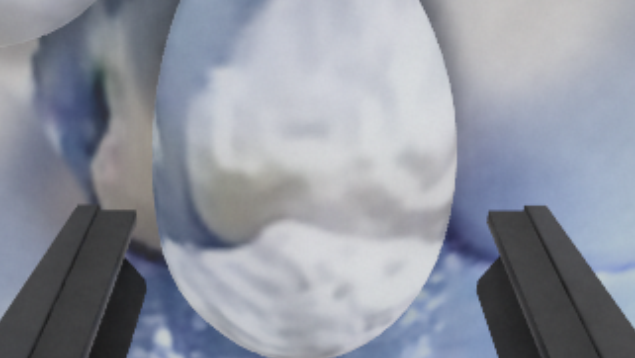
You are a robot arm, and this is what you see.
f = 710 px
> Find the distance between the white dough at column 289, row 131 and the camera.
159 mm
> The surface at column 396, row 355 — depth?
224 mm
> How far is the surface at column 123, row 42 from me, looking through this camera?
170 mm
